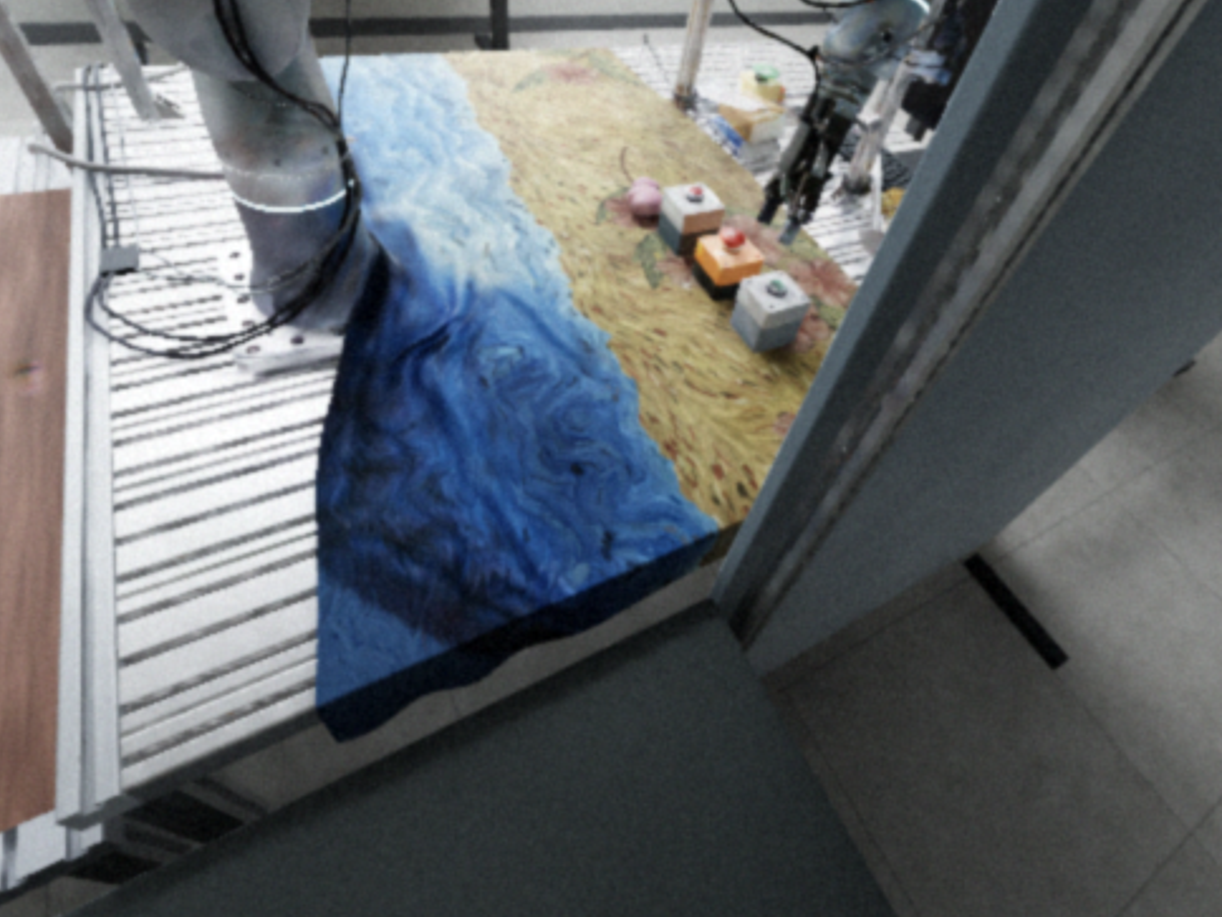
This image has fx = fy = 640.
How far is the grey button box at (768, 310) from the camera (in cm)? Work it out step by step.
Actual span ≈ 11.6 cm
Endpoints: (730, 322), (809, 298)
Span in the image = √((809 - 730)² + (322 - 298)²) = 83 px
Depth = focal length × actual span / span in the image = 640 × 11.6 / 83 = 89.4 cm
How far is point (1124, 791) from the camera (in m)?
1.306
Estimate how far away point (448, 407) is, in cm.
73.1
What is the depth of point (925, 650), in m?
1.438
